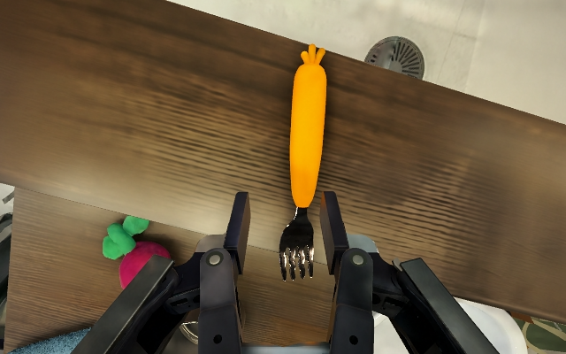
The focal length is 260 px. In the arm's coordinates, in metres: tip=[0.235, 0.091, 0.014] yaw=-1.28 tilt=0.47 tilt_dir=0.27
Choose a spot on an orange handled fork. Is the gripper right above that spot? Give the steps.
Orange handled fork: at (302, 111)
Where the gripper would land: (284, 187)
Error right in the image ~ 0.011 m
Error up in the image ~ 0.051 m
Image right, in the arm's axes = (cos(yaw), sin(yaw)) = (cos(-1.28), sin(-1.28)) = (0.287, -0.958)
Image up, in the arm's axes = (-sin(yaw), cos(yaw)) = (0.958, 0.287)
Move = error right * image right + error up * image up = 0.011 * (0.287, -0.958) + 0.051 * (0.958, 0.287) = (0.052, 0.004) m
Target = tip + move = (0.235, 0.091) + (0.052, 0.004) = (0.287, 0.095) m
Distance to move = sqrt(0.052**2 + 0.004**2) = 0.052 m
Lined up (within 0.02 m)? 0.052 >= 0.02, so no
